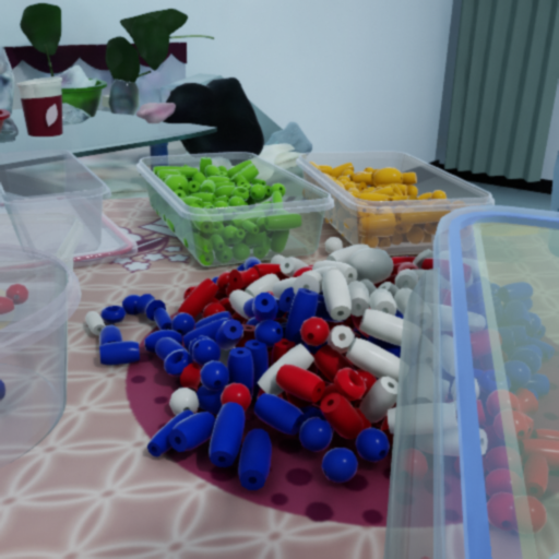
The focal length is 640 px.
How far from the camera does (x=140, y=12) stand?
166.0cm

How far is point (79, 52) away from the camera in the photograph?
1493 millimetres

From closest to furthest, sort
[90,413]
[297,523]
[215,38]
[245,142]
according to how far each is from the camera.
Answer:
[297,523]
[90,413]
[245,142]
[215,38]

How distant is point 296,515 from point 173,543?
0.054 metres

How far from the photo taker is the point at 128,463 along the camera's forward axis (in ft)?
1.022

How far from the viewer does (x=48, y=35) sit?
4.394ft

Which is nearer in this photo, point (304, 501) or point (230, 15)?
point (304, 501)

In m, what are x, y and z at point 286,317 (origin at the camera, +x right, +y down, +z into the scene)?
(0.005, 0.024, 0.409)

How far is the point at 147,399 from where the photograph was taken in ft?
1.197

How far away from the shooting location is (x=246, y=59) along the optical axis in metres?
2.029

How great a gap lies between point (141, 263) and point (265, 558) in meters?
0.353

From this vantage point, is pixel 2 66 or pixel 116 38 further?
pixel 116 38

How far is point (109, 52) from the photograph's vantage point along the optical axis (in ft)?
4.378

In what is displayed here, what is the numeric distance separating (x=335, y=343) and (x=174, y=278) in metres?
0.231

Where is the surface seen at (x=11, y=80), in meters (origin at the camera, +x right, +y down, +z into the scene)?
(-0.524, -0.389, 1.248)

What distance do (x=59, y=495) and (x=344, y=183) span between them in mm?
497

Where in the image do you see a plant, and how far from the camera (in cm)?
(151, 43), 146.0 cm

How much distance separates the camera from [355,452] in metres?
0.324
